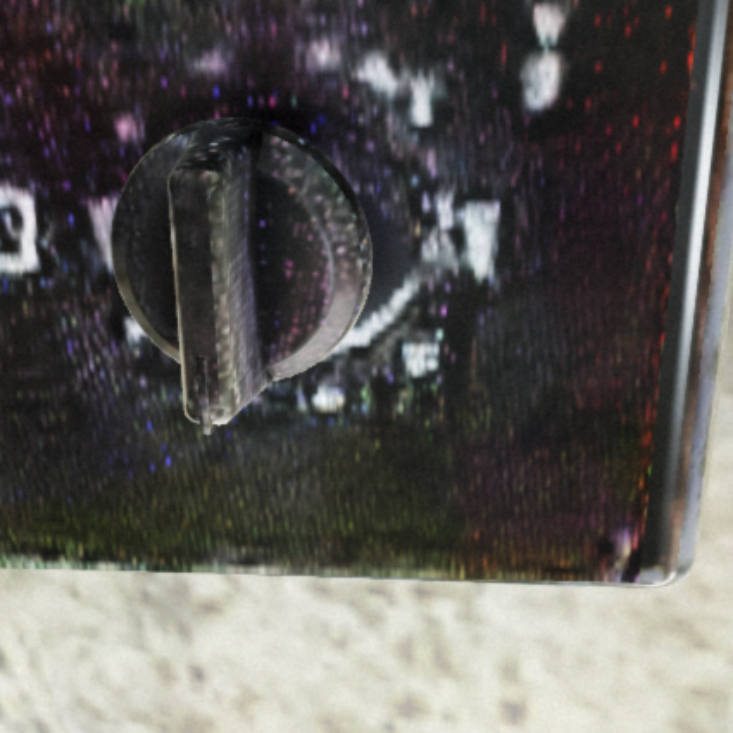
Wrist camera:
Prompt: From this photo, how wide is the burner knob at column 295, row 257? Roughly is fine.
Response: 4 cm

